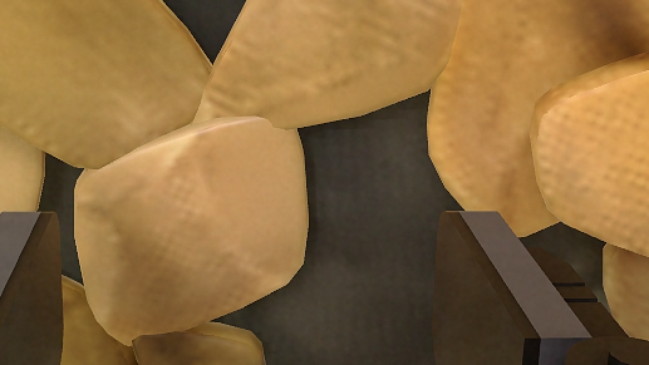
| the potato slice at <167, 217> side relative to gripper (left/right) | left |
| gripper tip distance to the point at <1, 172> | 50 millimetres |
| lateral correction for the point at <363, 223> | right by 20 millimetres |
| the point at <128, 345> left/right of gripper | left |
| the potato slice at <167, 217> forward separation from fingertips along the approach axis | 31 millimetres |
